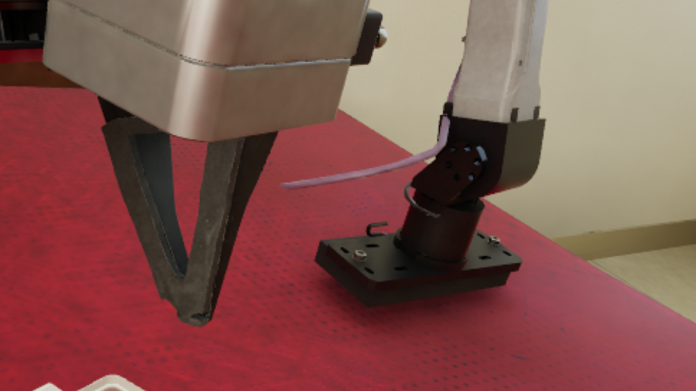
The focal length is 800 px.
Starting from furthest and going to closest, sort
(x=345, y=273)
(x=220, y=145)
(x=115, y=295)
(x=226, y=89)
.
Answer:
1. (x=345, y=273)
2. (x=115, y=295)
3. (x=220, y=145)
4. (x=226, y=89)

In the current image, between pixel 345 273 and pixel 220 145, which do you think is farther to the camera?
pixel 345 273

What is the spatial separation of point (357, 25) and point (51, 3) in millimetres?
51

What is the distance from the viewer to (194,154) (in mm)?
938

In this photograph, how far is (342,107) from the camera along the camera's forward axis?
1471 millimetres

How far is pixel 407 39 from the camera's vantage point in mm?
1494

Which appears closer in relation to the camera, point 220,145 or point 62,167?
point 220,145

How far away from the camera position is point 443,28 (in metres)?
1.54

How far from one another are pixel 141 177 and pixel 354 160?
0.82 m

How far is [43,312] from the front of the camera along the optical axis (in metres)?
0.57

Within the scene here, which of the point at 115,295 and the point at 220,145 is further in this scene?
the point at 115,295

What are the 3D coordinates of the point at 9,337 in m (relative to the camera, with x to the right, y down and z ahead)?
(-0.238, 0.099, 0.531)

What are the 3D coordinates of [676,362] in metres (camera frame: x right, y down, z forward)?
(0.297, 0.155, 0.766)

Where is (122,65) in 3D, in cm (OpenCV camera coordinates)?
(-3.5, -2.0, 12.1)

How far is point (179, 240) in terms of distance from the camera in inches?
9.43

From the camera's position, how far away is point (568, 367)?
2.353 ft

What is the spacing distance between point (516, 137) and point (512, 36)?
79mm

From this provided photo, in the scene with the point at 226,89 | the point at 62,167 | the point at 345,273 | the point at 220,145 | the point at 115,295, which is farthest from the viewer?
the point at 62,167

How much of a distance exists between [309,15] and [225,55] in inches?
0.71

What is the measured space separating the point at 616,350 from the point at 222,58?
719 millimetres

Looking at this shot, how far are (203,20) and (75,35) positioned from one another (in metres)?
0.03

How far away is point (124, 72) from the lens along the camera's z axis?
0.12 metres

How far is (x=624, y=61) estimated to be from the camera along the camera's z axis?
196.0 centimetres
